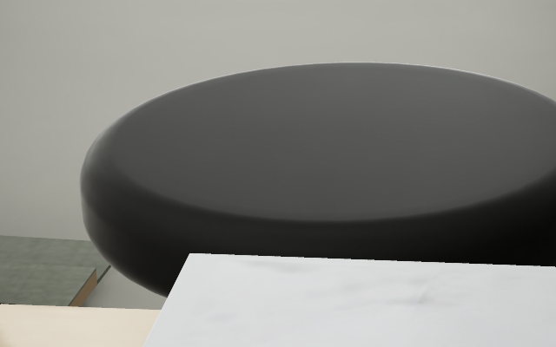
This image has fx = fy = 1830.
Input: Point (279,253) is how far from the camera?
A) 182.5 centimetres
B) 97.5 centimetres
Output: B
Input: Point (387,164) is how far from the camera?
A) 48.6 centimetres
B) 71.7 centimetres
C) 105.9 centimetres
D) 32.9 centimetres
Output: C
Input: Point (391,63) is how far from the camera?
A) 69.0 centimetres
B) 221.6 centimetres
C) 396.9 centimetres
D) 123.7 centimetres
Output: D
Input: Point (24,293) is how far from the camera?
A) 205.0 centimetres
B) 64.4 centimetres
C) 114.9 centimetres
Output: A
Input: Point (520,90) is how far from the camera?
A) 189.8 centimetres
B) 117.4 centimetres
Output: B
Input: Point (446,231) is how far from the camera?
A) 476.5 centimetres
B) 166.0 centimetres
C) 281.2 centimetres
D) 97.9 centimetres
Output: D
